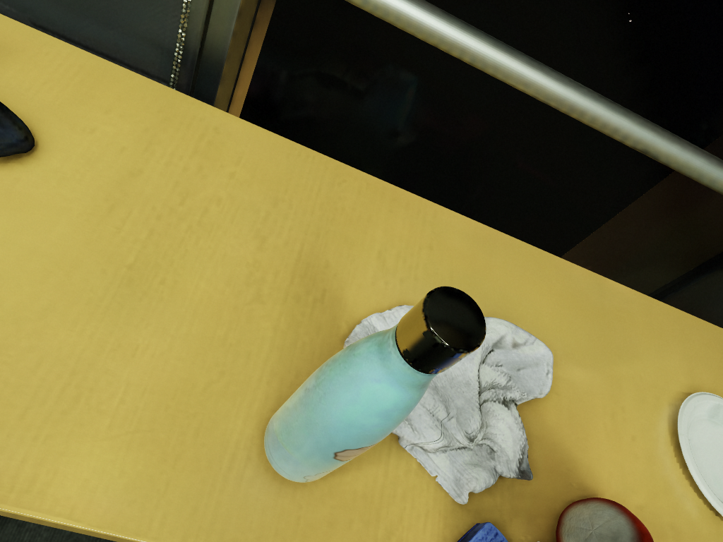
Q1. From this vantage point, how far off is the light blue bottle located at [331, 406]?
A: 0.20 m
B: 0.58 m
C: 0.34 m
A1. C

Q2. Which is further into the scene, the point at [321, 233] or the point at [69, 539]?
A: the point at [69, 539]
B: the point at [321, 233]
A2. A

Q3. Is the point at [536, 491] nearer to the camera than the point at [65, 452], or the other way round?
A: the point at [65, 452]
B: the point at [536, 491]
A3. A

Q4. Given the point at [12, 3] and the point at [567, 524], return the one closer to the camera.
A: the point at [12, 3]
B: the point at [567, 524]
A4. B

